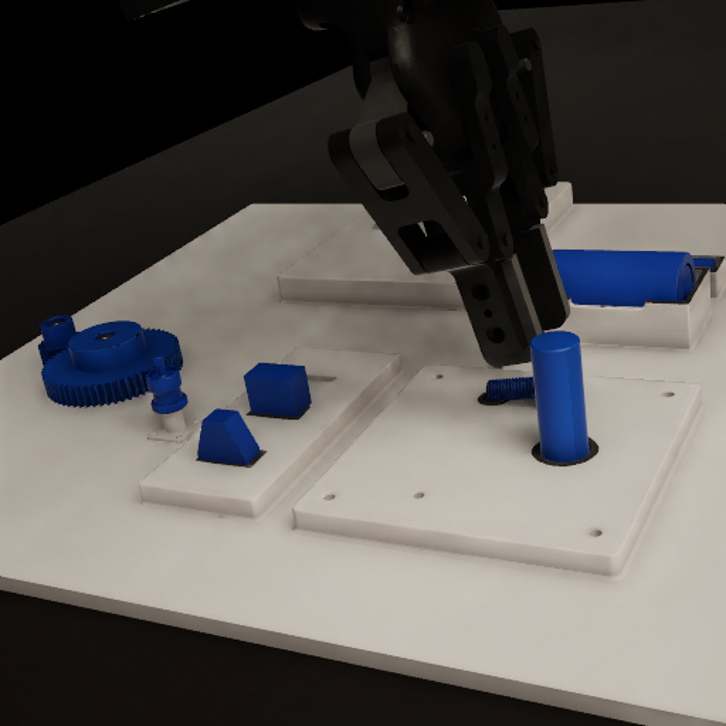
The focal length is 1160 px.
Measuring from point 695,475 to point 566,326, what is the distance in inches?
4.65

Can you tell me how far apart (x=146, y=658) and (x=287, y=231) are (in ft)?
1.25

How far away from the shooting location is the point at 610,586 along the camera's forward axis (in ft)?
1.09

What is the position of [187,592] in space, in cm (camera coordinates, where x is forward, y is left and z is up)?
(36.4, 5.5, -7.2)

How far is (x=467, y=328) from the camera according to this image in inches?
20.37

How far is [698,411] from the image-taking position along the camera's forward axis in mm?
415

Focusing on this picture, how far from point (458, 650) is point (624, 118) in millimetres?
594

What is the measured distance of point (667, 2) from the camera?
4.078 feet

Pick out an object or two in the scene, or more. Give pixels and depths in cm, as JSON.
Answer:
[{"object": "small blue cylindrical connector", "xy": [160, 387], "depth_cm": 45.2}, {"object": "small blue bolt", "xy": [515, 386], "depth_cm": 42.1}, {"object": "large blue gear", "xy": [111, 380], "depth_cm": 50.0}, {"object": "blue block", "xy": [281, 389], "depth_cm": 44.0}, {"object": "blue peg", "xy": [549, 353], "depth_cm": 36.7}]

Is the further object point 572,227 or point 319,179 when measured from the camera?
point 319,179

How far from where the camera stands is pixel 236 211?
0.77 meters

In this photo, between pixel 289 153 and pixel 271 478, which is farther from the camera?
pixel 289 153

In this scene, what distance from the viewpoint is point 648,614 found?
1.048 ft

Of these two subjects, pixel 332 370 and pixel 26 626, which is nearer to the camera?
pixel 26 626

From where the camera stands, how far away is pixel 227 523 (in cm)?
39.7

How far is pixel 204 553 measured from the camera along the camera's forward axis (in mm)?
382

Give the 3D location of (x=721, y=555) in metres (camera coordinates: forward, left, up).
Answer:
(0.339, -0.104, -0.056)

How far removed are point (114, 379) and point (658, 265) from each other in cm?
23.3
